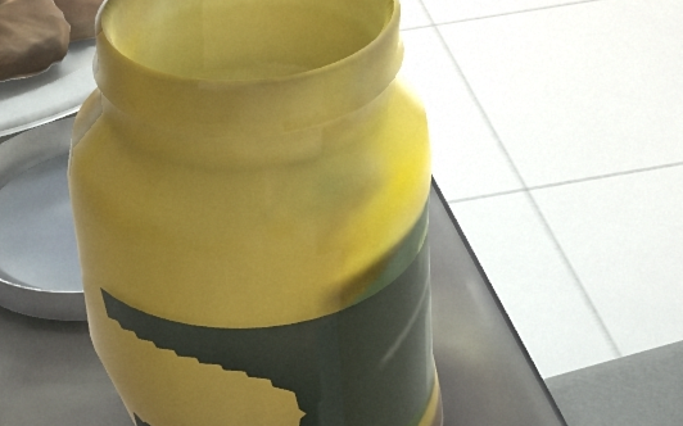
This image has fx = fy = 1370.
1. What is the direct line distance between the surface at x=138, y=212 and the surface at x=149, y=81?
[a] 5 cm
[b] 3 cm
b
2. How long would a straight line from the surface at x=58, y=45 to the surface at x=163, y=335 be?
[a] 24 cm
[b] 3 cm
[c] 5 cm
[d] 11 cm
a
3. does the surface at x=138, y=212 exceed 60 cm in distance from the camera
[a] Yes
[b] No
b
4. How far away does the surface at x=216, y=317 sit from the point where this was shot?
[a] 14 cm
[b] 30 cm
b
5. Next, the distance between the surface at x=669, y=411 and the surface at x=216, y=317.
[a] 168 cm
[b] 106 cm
b
